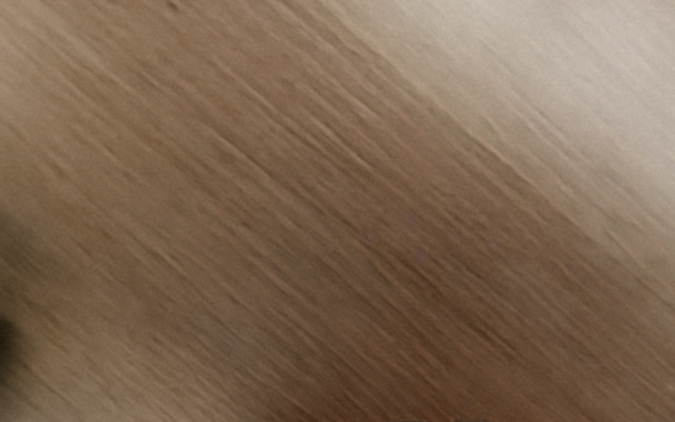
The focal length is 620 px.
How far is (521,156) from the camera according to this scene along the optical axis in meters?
0.155

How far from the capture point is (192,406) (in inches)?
6.79

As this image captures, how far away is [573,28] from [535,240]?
0.181 feet

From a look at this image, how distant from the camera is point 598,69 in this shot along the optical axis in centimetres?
15.1

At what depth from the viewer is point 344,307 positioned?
0.540 feet

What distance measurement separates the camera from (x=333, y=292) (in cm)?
16.5

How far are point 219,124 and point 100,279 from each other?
5.2cm

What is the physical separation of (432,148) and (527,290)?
4.5cm

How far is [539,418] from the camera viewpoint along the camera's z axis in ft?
0.520

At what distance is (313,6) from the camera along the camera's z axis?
0.161 m

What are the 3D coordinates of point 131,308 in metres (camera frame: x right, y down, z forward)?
(-0.053, 0.026, 0.173)

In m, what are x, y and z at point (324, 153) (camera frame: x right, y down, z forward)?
(-0.003, -0.015, 0.163)

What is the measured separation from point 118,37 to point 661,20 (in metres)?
0.139

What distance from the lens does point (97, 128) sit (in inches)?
6.75

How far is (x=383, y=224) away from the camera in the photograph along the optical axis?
162 mm

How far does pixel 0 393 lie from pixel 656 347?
17.6 cm

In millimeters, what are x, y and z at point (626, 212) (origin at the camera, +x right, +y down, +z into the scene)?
(76, 0, 152)

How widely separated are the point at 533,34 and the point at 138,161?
4.22 inches
